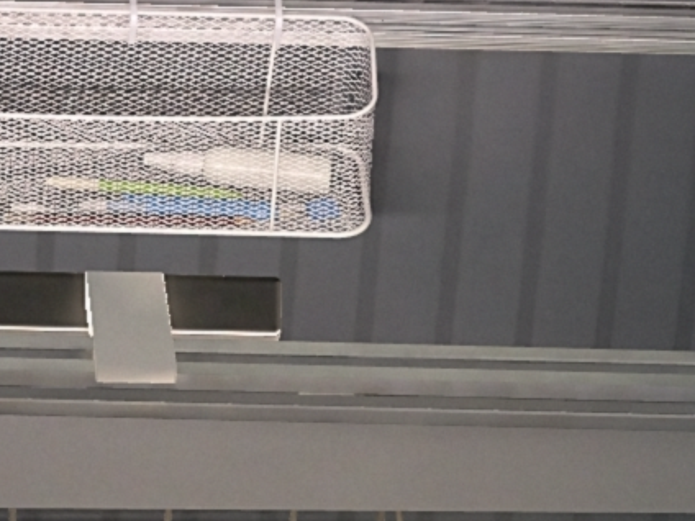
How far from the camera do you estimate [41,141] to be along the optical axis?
439.0cm

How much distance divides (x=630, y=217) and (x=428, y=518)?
303mm

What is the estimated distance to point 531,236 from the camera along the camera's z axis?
4.509 m

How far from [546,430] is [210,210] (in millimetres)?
1090

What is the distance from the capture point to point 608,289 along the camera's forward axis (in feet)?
14.904

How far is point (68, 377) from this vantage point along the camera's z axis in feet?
10.572

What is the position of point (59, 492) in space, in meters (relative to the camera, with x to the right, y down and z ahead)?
(-0.146, 0.118, 3.270)

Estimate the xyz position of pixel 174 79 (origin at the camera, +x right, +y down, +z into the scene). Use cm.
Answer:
(-11.8, -12.4, 440.7)

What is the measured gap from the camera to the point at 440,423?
325.0 cm

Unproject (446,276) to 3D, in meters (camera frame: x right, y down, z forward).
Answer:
(0.070, 0.011, 4.528)

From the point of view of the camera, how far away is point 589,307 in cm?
455.2

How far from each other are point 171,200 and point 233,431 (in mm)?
1095

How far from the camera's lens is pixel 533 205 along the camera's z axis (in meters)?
4.492

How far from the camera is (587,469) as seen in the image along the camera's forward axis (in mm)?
3284

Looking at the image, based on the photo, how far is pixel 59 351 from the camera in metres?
3.240
